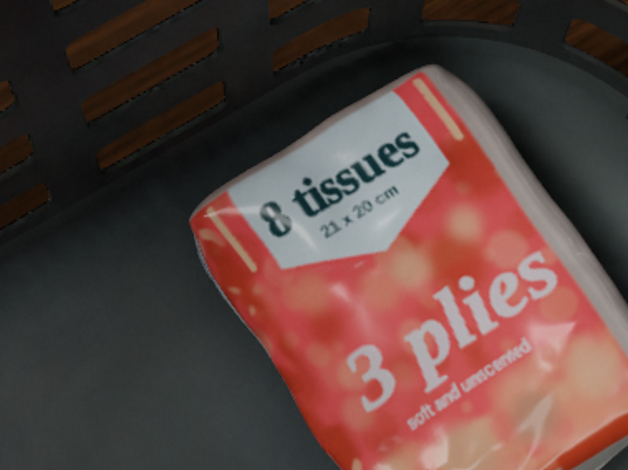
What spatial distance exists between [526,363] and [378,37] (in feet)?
0.215

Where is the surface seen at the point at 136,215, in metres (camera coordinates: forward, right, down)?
(0.425, -0.032, -0.003)

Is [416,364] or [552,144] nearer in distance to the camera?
[416,364]

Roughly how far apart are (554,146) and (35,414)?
0.352 feet

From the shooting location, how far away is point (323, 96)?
42.9cm

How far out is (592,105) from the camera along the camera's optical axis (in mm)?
428

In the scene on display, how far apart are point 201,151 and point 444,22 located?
5.0cm

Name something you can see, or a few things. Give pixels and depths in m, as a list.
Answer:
- pink tissue pack (491, 412): 0.396 m

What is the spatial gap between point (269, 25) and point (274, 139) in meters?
0.044

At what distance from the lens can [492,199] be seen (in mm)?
398

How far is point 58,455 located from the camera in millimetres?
418

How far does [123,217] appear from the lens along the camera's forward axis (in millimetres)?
423

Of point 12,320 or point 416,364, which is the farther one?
point 12,320

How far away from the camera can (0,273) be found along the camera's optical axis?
41.7 centimetres

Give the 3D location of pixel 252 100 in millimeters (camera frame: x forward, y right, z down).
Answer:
(415, -11, -24)

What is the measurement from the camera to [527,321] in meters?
0.396

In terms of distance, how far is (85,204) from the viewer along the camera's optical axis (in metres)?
0.413

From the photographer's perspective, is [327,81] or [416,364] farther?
[327,81]
